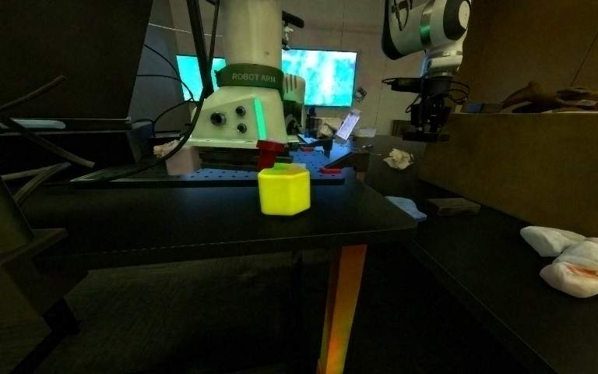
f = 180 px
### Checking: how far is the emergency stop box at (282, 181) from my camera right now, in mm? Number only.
216

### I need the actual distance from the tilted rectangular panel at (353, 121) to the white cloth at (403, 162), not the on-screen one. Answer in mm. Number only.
652

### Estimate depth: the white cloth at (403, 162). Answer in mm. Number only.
923

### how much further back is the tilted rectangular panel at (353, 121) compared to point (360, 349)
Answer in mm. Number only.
611

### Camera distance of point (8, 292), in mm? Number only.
148

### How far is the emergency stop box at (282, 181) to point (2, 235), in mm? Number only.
234

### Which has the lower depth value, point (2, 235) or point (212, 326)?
point (2, 235)

